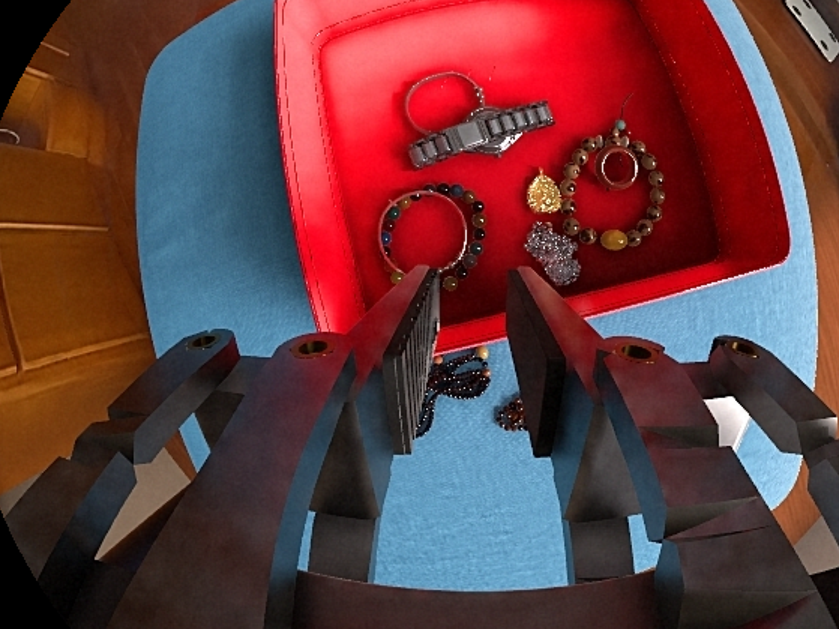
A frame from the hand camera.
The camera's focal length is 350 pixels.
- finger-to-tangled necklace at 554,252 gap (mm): 103
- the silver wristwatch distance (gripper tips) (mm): 116
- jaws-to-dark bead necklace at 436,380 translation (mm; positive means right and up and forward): (-22, -75, 76)
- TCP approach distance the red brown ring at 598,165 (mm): 97
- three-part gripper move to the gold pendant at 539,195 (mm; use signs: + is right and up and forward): (39, 33, 101)
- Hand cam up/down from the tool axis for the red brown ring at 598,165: up
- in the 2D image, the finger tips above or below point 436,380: above
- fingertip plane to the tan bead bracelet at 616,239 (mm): 87
